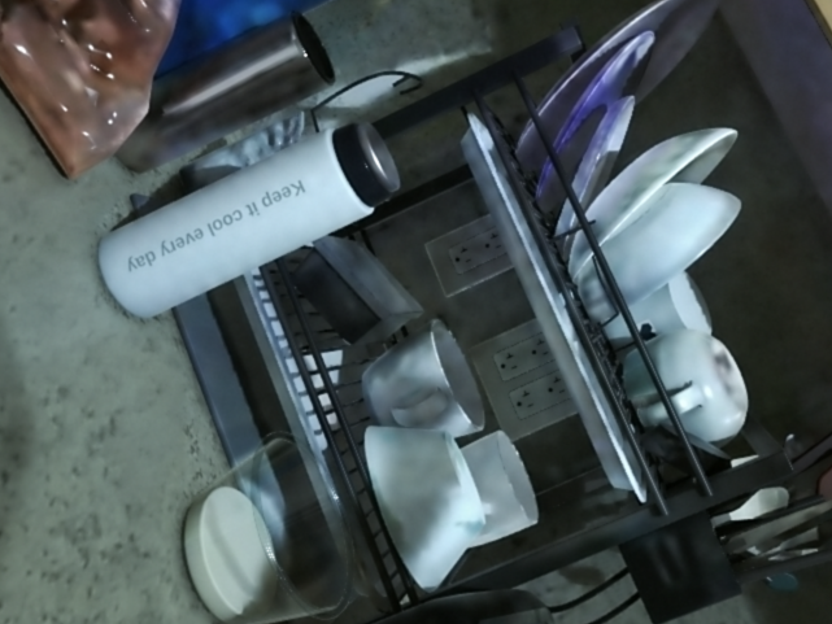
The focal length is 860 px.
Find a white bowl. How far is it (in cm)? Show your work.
Location: (438, 476)
Edge pixels: (399, 428), (454, 564)
Apparent size = sqrt((454 - 399)^2 + (564 - 428)^2) = 147 px
Physical size: about 11.8 cm
Depth = focal length * physical size / apparent size = 860 * 11.8 / 147 = 69.0 cm
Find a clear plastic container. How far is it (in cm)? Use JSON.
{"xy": [286, 570], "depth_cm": 65.6}
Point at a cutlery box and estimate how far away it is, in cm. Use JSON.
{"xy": [696, 572], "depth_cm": 66.8}
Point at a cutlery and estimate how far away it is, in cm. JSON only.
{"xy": [752, 540], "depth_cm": 69.2}
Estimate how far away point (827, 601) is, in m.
0.896
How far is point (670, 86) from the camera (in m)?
1.018
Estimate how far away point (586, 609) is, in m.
0.931
